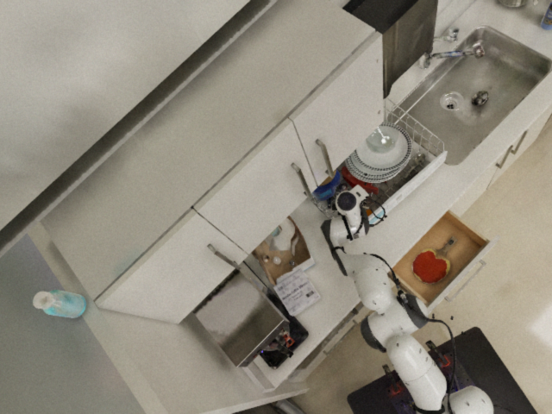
<question>How much extra distance from the camera does the point at (x=273, y=360) have compared with the cabinet door seen at (x=329, y=134) (centimeters)?</question>
<answer>~49 centimeters</answer>
<question>What distance separates the dish rack seen at (x=415, y=183) from the cabinet door seen at (x=329, y=134) (centimeters)?</question>
<answer>~68 centimeters</answer>
<question>How much distance lies between the point at (x=523, y=53) and the point at (x=526, y=120), point to point (centimeters)?</question>
<answer>~41 centimeters</answer>
<question>What is the true 3D distance from the point at (x=477, y=91) to the red table tennis paddle seen at (x=430, y=268) (centimeters)?</question>
<answer>~95 centimeters</answer>
<question>How distant is the point at (x=273, y=360) from the point at (x=442, y=392) (centimeters)?</question>
<answer>~78 centimeters</answer>
<question>What's the straight distance from the point at (x=441, y=243) over to the point at (x=26, y=389) (centimeters)?</question>
<answer>~168 centimeters</answer>
